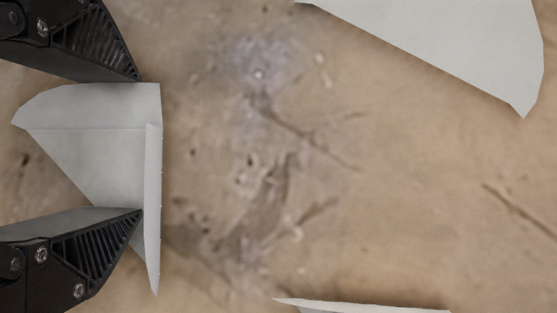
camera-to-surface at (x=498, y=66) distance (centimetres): 17.9
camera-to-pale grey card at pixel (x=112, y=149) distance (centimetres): 19.5
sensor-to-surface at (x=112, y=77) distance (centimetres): 17.9
